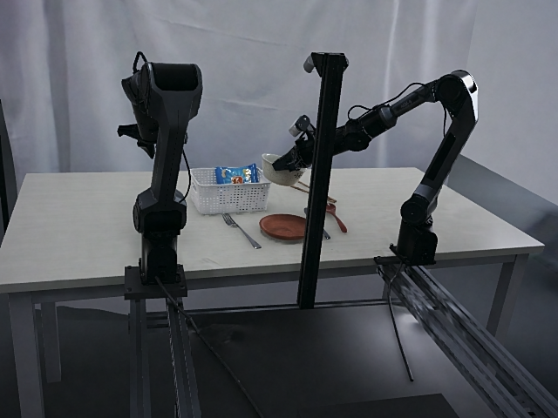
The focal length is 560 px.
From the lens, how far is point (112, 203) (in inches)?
61.51

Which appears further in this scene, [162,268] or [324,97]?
[162,268]

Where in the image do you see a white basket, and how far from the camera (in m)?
(212, 198), 1.525 m

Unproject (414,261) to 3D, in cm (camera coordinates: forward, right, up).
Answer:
(128.6, 31.4, -12.2)

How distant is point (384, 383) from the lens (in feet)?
3.185

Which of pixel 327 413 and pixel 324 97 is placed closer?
pixel 327 413

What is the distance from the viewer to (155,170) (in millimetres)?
1040

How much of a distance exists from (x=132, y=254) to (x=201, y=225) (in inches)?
9.48

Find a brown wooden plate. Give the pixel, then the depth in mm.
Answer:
(296, 231), 1461 mm

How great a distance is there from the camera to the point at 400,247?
1.319 m

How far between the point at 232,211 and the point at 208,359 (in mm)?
628

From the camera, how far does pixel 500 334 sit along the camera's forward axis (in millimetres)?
1684

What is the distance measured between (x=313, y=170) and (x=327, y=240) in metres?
0.405

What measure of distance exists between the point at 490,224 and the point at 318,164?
829 millimetres

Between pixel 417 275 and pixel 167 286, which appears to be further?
pixel 417 275

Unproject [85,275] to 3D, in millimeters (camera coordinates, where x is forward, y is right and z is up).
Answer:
(1181, -410, -142)

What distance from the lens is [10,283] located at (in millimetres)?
1128

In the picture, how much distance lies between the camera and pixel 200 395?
0.903 m

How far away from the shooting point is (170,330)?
3.367 ft
